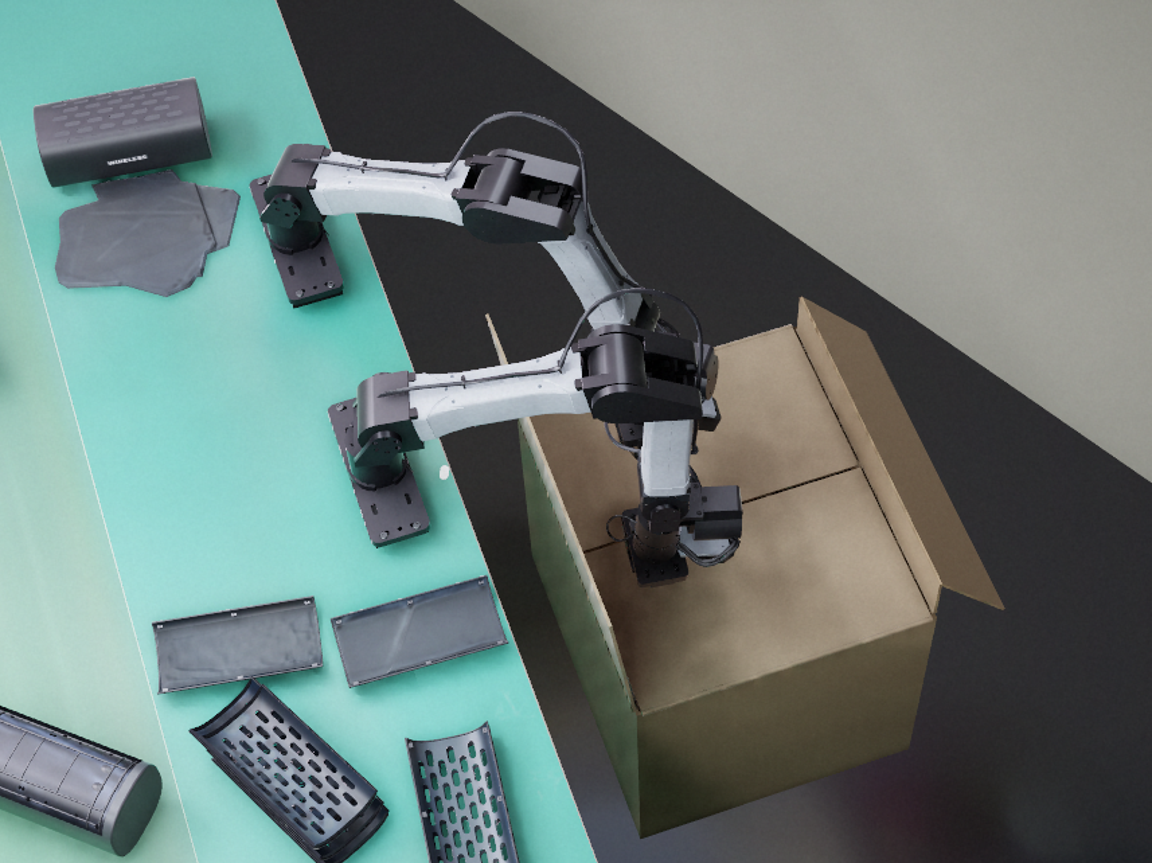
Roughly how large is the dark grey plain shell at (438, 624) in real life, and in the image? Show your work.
Actual size: about 18.1 cm
Edges: (339, 653), (496, 608)
Size in pixels = sqrt((496 - 339)^2 + (653 - 608)^2) = 163 px
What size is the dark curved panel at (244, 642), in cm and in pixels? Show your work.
Actual size: about 18.1 cm
Edges: (157, 657), (319, 630)
Size in pixels = sqrt((319 - 157)^2 + (657 - 630)^2) = 164 px
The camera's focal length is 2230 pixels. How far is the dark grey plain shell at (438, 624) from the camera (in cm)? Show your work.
Distance = focal length * actual size / size in pixels = 2230 * 18.1 / 163 = 247.6 cm
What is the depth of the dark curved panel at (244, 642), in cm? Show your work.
Distance = focal length * actual size / size in pixels = 2230 * 18.1 / 164 = 246.1 cm
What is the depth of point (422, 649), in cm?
247.4
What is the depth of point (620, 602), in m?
2.877
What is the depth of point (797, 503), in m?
2.950
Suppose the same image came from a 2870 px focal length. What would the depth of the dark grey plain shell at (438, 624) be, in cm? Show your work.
Distance = focal length * actual size / size in pixels = 2870 * 18.1 / 163 = 318.7 cm
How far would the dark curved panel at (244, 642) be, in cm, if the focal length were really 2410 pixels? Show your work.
Distance = focal length * actual size / size in pixels = 2410 * 18.1 / 164 = 266.0 cm
